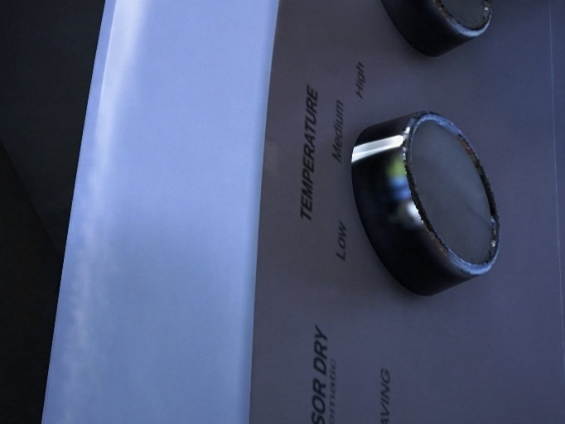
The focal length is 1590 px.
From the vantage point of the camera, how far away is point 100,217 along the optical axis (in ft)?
1.32

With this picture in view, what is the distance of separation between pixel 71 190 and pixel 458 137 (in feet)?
2.11

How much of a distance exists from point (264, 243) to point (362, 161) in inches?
2.23

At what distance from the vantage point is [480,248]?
448 millimetres

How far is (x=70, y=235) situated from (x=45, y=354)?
0.70 meters

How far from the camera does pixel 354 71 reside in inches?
17.93

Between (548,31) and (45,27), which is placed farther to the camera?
(45,27)

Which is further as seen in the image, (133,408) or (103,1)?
(103,1)

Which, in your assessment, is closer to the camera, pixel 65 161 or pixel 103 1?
pixel 103 1

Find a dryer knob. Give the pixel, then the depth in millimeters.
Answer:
[432, 182], 436 millimeters

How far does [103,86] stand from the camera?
430 mm

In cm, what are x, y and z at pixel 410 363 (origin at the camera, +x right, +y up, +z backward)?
(3.5, -4.1, -43.1)

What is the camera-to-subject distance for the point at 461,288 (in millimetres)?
468

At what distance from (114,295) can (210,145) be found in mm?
47

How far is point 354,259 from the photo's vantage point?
16.67 inches

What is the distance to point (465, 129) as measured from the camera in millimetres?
503

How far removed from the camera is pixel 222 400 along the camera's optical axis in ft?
1.20

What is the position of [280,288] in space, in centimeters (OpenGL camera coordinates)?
(-0.1, -1.9, -39.0)
